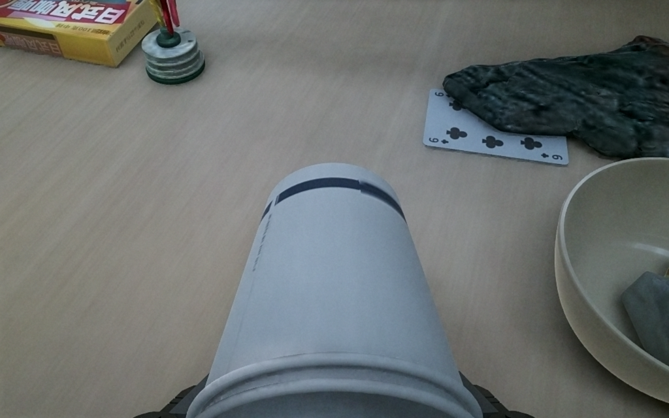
Looking through the camera, the paper cup seen at 293,308 is about 13.4 cm away.
Point 97,136 sits 33.1 cm from the camera.
Seen from the camera, point 291,365 lies at a depth of 11.8 cm.
Taking depth into account, point 97,136 and the paper cup seen at 293,308 are 25.2 cm apart.
Comparing point 557,32 with point 532,225, the nearer to the camera is point 532,225.
From where the picture was taken, point 405,373 is about 12.0 cm away.
In the depth comparison of point 16,27 and point 639,279, the closer one is point 639,279.
The distance separating point 405,373 and point 16,27 is roughly 38.7 cm.
